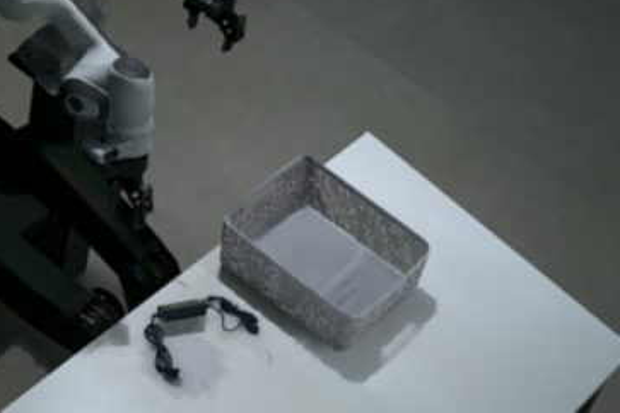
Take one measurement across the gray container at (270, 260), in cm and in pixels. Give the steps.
Physical size ≈ 31.0 cm
Opposite edges: (276, 306), (364, 194)
Size in the image = √((364 - 276)² + (306 - 194)²) = 142 px
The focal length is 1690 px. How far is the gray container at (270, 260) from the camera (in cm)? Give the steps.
Depth = focal length × physical size / size in the image = 1690 × 31.0 / 142 = 368.9 cm
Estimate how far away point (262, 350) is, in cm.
336.8
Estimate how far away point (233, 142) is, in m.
4.828
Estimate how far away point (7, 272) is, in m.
3.664
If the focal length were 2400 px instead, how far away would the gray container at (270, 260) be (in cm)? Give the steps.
Depth = focal length × physical size / size in the image = 2400 × 31.0 / 142 = 523.9 cm
